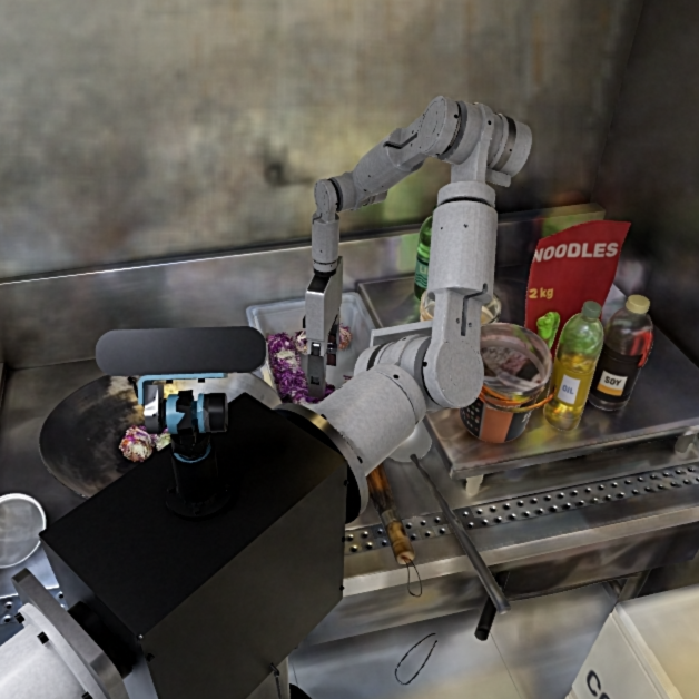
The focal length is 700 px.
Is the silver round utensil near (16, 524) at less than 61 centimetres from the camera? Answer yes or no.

No.

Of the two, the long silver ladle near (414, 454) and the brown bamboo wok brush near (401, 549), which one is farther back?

long silver ladle

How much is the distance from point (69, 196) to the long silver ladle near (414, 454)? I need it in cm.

92

